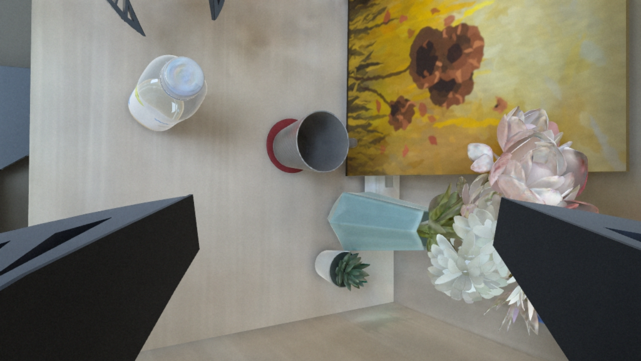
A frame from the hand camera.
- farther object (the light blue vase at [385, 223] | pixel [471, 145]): the light blue vase at [385, 223]
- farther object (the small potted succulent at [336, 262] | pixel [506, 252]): the small potted succulent at [336, 262]
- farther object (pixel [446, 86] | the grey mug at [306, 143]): the grey mug at [306, 143]
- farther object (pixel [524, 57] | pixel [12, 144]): pixel [12, 144]
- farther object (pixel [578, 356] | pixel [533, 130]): pixel [533, 130]
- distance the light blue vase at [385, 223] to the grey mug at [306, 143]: 19.5 cm
